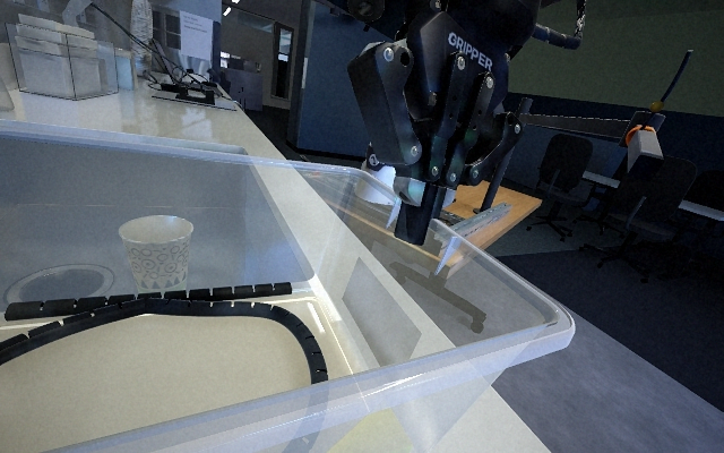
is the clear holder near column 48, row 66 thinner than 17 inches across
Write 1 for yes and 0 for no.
1
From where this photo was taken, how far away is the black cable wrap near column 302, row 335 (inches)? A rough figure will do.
8 inches.
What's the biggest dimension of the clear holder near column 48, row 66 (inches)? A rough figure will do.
12 inches.
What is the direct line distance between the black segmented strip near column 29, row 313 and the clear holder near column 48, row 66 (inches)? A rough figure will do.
37 inches.
